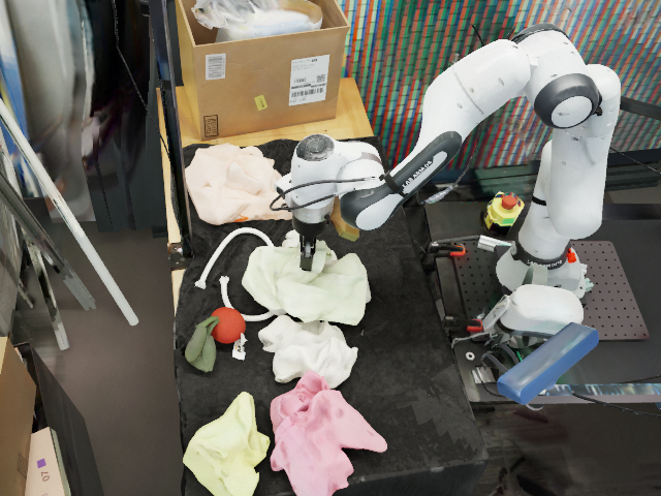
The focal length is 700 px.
depth of the white rope @ (200,281):
5 ft
depth of the yellow towel @ (231,456):
4 ft
depth of the white towel @ (316,336):
5 ft
depth of the point at (277,84):
6 ft
depth of the point at (294,226):
5 ft
depth of the point at (28,458):
5 ft
range to the point at (212,175):
6 ft
